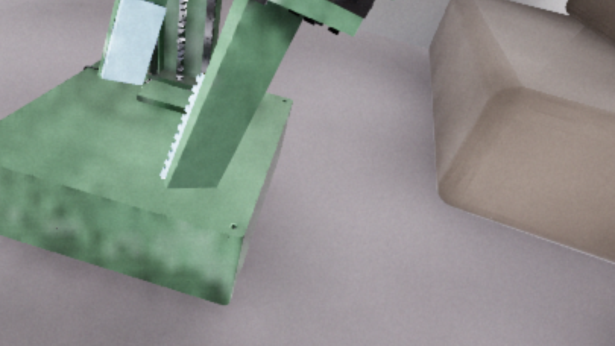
[request] Would you say the point at x=211, y=96 lies more than 200 mm from where the camera is?
[reply] no
[request] Checking: how far is the point at x=189, y=243 from my camera right now? (in millimeters) Just the number.
[reply] 612
[request] Find the difference in distance from the camera, the point at x=161, y=147 versus the point at x=251, y=29. (in millimeters) Just the number.
[reply] 591
[request] how about the point at x=123, y=62, is it farther than 410 mm from the camera
[reply] no
